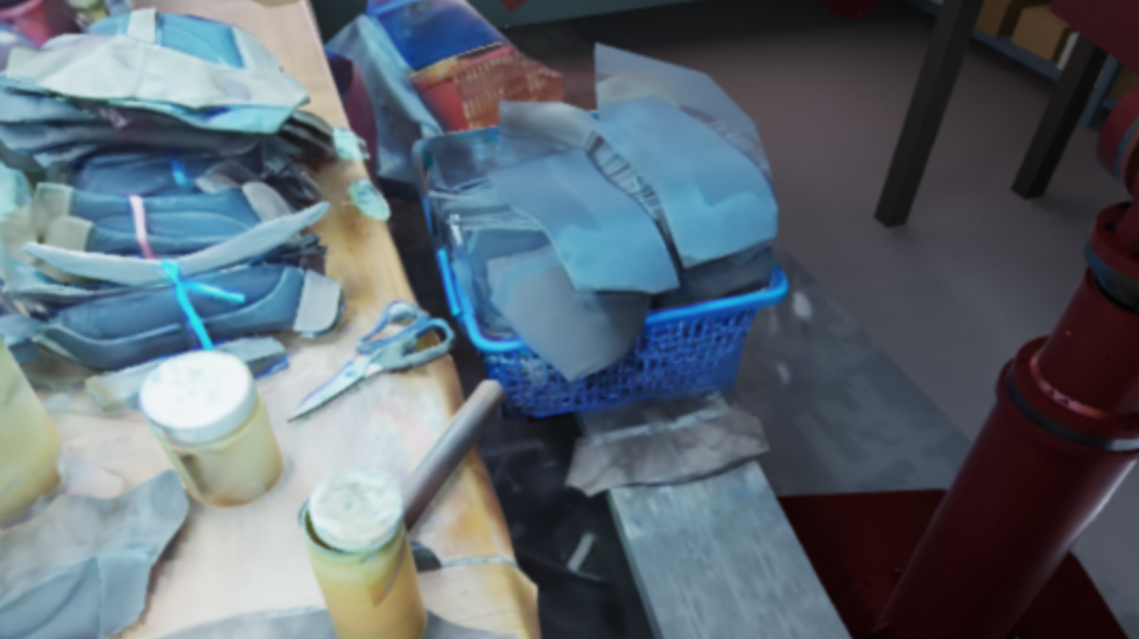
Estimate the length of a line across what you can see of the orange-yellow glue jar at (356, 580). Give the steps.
Actual size ≈ 5.9 cm
Endpoints: (321, 589), (413, 566)
Size in the image = √((413 − 321)² + (589 − 566)²) = 95 px
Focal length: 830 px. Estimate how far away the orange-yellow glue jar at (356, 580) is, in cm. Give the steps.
Distance from the camera = focal length × actual size ÷ size in the image = 830 × 5.9 ÷ 95 = 51.5 cm
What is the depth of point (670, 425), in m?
1.115
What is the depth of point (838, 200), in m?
2.396
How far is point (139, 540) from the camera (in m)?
0.633
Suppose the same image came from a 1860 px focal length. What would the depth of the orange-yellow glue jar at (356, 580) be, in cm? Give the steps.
Distance from the camera = focal length × actual size ÷ size in the image = 1860 × 5.9 ÷ 95 = 115.5 cm
